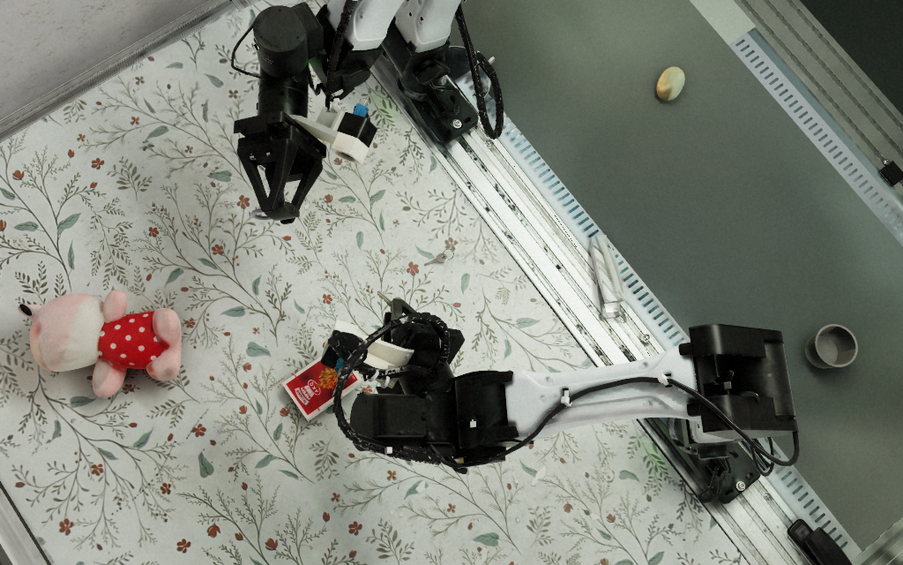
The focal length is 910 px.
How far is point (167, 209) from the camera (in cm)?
124.5
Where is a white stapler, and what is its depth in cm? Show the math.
Pixel: (610, 309)
Opposite edges: (600, 235), (615, 317)
Size in the image = √((615 − 600)² + (317 − 235)²) = 83 px
True size ≈ 11.4 cm
Depth = focal length × true size ÷ size in the image = 910 × 11.4 ÷ 83 = 125.0 cm
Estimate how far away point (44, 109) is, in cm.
129.1
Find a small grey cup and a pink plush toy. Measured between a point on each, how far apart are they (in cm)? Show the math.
Small grey cup: pixel (832, 338), depth ≈ 124.9 cm
Pink plush toy: pixel (115, 338), depth ≈ 112.8 cm
Difference in the image plane ≈ 93.7 cm
Depth difference = 124.9 − 112.8 = 12.1 cm
Straight-line distance = √(difference in the image plane² + depth difference²) = √(93.7² + 12.1²) = 94.5 cm
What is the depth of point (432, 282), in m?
1.244
